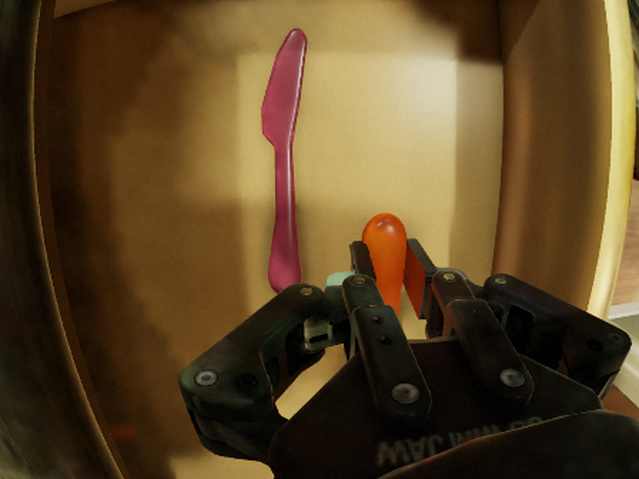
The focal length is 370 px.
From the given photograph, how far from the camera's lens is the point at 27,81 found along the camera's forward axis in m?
0.076

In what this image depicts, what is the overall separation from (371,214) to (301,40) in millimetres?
119

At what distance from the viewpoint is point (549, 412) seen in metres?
0.067

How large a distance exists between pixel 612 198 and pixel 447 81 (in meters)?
0.129

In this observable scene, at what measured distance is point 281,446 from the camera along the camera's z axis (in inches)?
2.63

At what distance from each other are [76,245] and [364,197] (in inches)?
8.58

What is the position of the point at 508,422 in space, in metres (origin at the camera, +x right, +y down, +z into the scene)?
(0.041, 0.041, 0.066)

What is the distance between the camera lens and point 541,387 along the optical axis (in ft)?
0.245

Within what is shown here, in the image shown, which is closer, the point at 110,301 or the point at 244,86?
the point at 244,86

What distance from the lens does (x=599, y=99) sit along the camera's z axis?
11.7 centimetres

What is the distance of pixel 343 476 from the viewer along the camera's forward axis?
5.9cm

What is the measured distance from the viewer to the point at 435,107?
0.213 metres

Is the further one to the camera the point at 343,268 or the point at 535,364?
the point at 343,268

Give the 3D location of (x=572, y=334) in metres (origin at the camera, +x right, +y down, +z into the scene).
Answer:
(0.076, 0.029, 0.089)

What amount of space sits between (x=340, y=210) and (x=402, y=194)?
4.1cm

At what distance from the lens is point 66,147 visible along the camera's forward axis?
8.64 inches

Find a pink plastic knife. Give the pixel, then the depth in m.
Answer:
(277,90), 0.209 m

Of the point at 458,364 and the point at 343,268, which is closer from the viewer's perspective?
the point at 458,364
